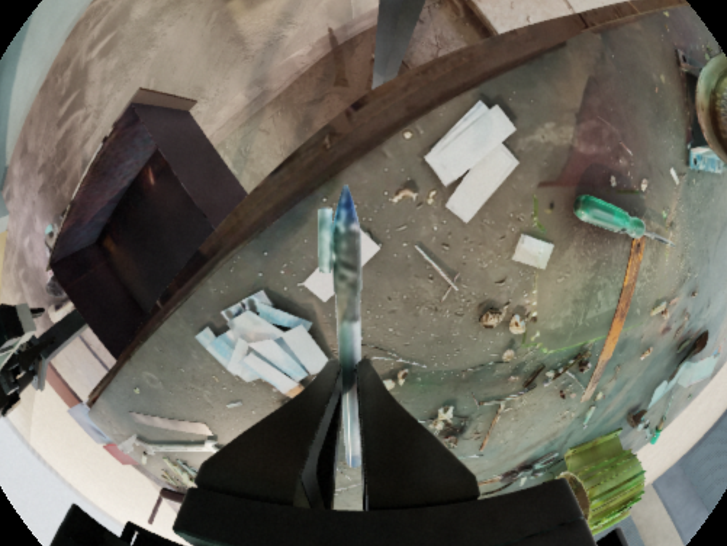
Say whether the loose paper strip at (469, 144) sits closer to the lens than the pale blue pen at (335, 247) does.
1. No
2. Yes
1
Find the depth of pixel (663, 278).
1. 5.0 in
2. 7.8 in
2
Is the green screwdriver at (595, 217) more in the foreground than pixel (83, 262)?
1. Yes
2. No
1
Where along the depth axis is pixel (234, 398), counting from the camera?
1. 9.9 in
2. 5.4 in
1
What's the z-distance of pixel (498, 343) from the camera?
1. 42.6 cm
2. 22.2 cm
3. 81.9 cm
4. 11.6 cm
2
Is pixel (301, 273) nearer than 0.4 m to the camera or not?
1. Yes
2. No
1
